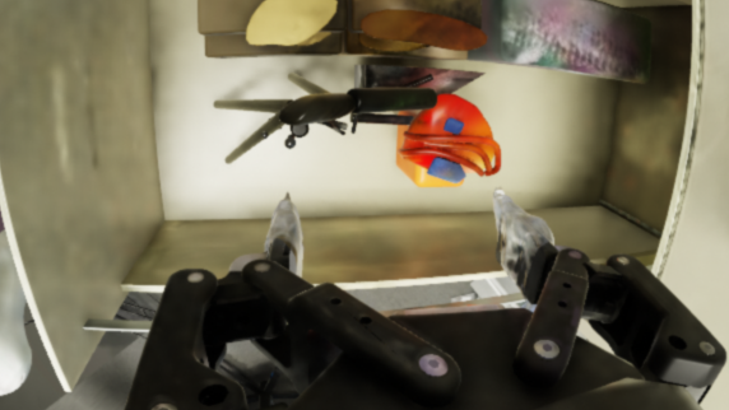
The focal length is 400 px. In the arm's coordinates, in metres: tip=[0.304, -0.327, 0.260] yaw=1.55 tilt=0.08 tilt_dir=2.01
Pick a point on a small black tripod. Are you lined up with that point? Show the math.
Small black tripod: pixel (395, 99)
Going straight down, the gripper lands at: (338, 129)
Error right in the picture: about 0.025 m
Error up in the picture: about 0.037 m
Picture right, in the arm's axes = (cos(yaw), sin(yaw)) = (cos(1.55), sin(1.55)) = (0.021, 1.000)
Picture up, in the arm's axes = (-sin(yaw), cos(yaw)) = (-1.000, 0.021)
Move = error right * picture right + error up * picture up = 0.025 * (0.021, 1.000) + 0.037 * (-1.000, 0.021) = (-0.036, 0.026) m
New position = tip + move = (0.304, -0.327) + (-0.036, 0.026) = (0.268, -0.301) m
Length of the move = sqrt((-0.036)^2 + 0.026^2) = 0.044 m
Lined up (within 0.02 m)? 0.044 >= 0.02, so no
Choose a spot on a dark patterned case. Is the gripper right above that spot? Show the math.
Dark patterned case: pixel (599, 37)
Going straight down, the gripper lands at: (338, 129)
Error right in the picture: about 0.285 m
Error up in the picture: about 0.113 m
Picture right, in the arm's axes = (cos(yaw), sin(yaw)) = (cos(1.55), sin(1.55)) = (0.021, 1.000)
Picture up, in the arm's axes = (-sin(yaw), cos(yaw)) = (-1.000, 0.021)
Move = error right * picture right + error up * picture up = 0.285 * (0.021, 1.000) + 0.113 * (-1.000, 0.021) = (-0.107, 0.287) m
New position = tip + move = (0.304, -0.327) + (-0.107, 0.287) = (0.197, -0.040) m
Length of the move = sqrt((-0.107)^2 + 0.287^2) = 0.306 m
Lined up (within 0.02 m)? 0.306 >= 0.02, so no
